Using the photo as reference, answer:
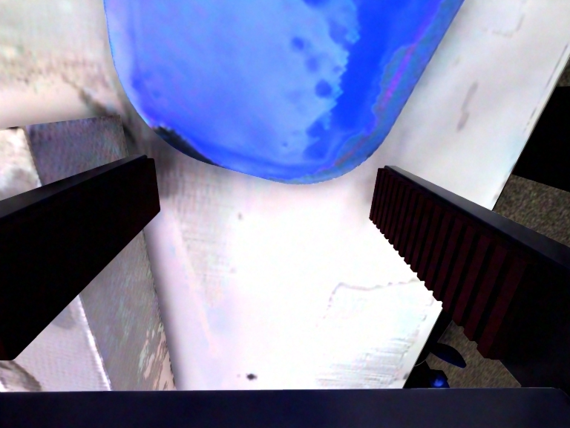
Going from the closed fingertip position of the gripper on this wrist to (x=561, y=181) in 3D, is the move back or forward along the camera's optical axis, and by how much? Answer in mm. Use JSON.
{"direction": "forward", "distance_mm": 311}

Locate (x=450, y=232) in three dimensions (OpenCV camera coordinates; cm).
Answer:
(3.9, 0.4, 6.6)

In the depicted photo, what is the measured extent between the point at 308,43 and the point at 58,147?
3.03 inches

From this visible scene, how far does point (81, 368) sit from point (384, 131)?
0.439 feet

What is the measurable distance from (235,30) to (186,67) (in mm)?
21

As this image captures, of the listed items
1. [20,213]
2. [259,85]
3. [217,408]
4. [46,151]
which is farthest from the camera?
[259,85]

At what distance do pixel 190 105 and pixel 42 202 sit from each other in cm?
5.9

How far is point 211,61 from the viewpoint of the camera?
0.294ft

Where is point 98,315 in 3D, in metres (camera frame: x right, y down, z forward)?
(-0.063, 0.034, 0.094)

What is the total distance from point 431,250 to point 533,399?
0.174ft

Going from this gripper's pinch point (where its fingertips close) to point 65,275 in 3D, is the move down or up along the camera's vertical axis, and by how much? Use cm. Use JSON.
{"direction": "down", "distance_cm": 2.7}

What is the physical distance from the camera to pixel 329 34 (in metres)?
0.082

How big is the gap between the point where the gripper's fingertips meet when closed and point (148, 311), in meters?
0.084

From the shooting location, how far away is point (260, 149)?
110mm

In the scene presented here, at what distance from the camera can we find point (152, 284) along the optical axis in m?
0.136

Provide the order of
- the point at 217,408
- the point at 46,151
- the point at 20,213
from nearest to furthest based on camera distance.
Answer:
1. the point at 217,408
2. the point at 20,213
3. the point at 46,151

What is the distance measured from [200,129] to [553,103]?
2.060 feet

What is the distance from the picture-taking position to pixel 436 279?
7.1 centimetres

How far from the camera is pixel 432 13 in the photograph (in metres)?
0.075

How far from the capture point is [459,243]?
62mm

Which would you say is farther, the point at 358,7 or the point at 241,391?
the point at 358,7

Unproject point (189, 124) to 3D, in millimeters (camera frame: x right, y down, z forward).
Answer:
(-36, -34, 105)

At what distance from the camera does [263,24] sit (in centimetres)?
8.2

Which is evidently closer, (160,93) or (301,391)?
(301,391)

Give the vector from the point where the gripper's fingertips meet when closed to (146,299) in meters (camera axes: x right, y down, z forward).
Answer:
(-0.057, 0.054, 0.008)

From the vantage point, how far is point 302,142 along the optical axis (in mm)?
106
